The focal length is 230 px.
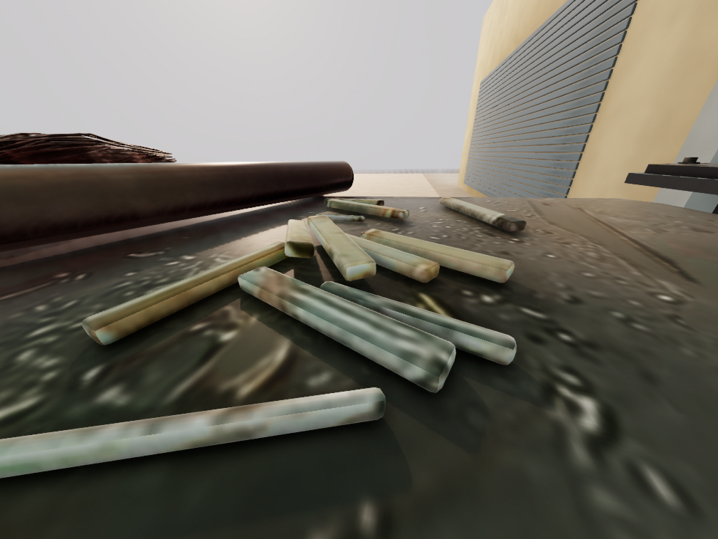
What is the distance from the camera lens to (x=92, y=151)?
5.45 inches

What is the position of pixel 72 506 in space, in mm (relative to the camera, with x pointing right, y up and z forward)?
(-30, -25, 25)

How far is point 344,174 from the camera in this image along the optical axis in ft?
0.67

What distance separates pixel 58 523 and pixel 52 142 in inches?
7.80

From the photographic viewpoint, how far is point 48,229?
0.271 feet

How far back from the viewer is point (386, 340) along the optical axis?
0.04 metres

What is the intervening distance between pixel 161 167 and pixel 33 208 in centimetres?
4.3

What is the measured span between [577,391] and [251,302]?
0.214 feet

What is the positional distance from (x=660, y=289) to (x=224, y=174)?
6.82 inches

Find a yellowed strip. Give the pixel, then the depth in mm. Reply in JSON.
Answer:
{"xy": [154, 309], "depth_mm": 50}

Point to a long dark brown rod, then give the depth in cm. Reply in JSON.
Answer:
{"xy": [38, 202], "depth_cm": 7.9}

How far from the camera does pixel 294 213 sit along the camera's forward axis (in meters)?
0.14

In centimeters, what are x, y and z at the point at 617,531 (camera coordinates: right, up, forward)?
(2.5, -2.5, 2.2)

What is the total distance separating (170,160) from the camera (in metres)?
0.19

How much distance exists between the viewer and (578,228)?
10.8 centimetres

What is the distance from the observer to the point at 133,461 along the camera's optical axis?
0.094ft

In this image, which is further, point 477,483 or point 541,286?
point 541,286

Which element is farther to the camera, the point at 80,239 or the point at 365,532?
the point at 80,239

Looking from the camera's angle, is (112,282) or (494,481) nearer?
(494,481)
